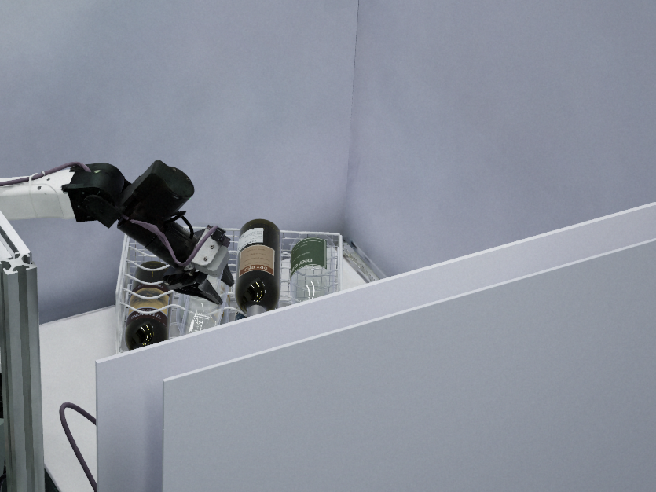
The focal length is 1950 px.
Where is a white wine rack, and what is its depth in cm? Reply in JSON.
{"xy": [123, 288], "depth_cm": 324.9}
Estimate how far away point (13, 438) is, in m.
1.879
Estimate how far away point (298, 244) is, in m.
3.286
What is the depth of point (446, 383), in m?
2.013
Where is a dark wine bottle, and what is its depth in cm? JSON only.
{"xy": [260, 235], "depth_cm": 329.1}
